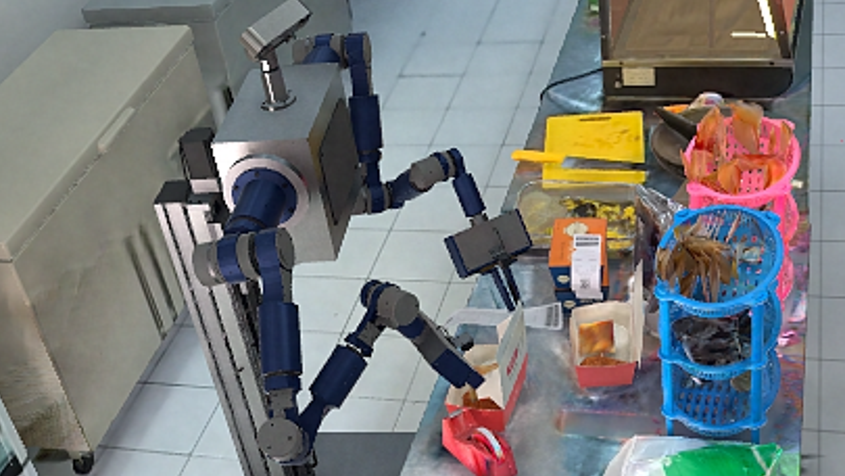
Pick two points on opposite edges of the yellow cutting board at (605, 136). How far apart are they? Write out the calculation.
Real size ≈ 24.1 cm
Opposite edges: (546, 136), (642, 136)
Size in the image = 642 - 546 = 96 px
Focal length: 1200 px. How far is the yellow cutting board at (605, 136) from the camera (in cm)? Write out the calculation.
Depth = focal length * real size / size in the image = 1200 * 24.1 / 96 = 301.2 cm
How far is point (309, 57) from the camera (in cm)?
244.6
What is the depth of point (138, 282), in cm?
365.4
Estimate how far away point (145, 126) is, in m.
3.655
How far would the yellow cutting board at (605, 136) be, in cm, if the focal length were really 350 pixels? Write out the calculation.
Depth = focal length * real size / size in the image = 350 * 24.1 / 96 = 87.9 cm
